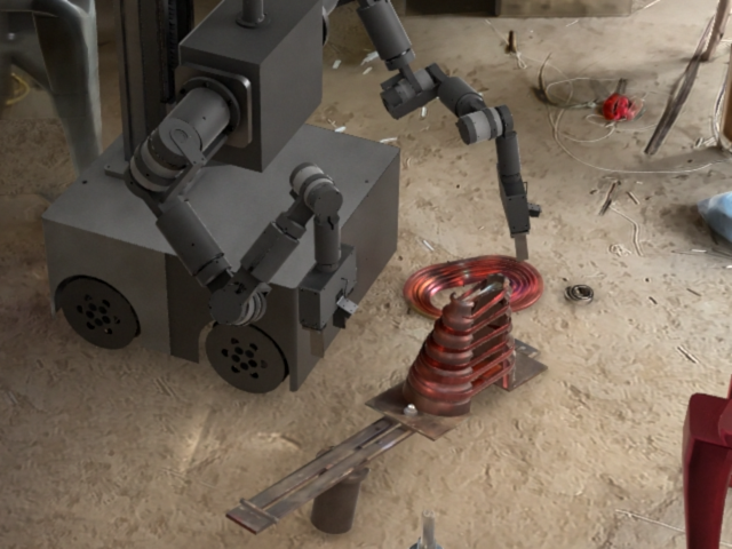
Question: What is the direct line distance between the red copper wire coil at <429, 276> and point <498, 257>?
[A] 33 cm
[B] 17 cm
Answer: [B]

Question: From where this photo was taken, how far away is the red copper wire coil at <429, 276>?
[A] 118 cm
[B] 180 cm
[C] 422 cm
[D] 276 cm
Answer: [C]

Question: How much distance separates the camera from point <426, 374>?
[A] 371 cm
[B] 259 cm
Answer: [A]

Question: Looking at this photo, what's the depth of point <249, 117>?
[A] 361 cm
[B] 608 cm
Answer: [A]

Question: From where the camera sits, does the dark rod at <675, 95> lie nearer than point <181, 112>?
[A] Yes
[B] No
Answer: [B]

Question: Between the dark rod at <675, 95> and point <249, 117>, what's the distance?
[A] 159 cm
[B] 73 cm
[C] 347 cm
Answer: [A]

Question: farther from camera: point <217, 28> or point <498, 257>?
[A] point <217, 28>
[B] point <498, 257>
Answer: [B]

